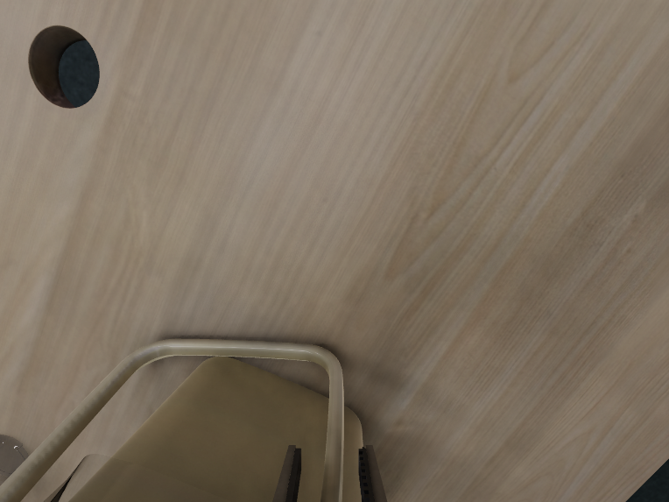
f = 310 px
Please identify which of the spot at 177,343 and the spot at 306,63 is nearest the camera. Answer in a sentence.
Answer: From the camera's viewpoint, the closer of the spot at 177,343 and the spot at 306,63 is the spot at 306,63.
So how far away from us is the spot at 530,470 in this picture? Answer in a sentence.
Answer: From the viewpoint of this photo, the spot at 530,470 is 9.6in away.
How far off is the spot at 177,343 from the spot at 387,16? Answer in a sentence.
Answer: The direct distance between the spot at 387,16 and the spot at 177,343 works out to 10.4in.
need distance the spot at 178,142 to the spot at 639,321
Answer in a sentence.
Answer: The Euclidean distance from the spot at 178,142 to the spot at 639,321 measures 13.4in.
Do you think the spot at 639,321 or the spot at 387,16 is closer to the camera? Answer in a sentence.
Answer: The spot at 639,321 and the spot at 387,16 differ in depth, and the closer of them is the spot at 387,16.
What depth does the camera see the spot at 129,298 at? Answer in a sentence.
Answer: From where the picture was taken, the spot at 129,298 is about 9.4in away.
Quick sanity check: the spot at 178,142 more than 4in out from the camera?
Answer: yes
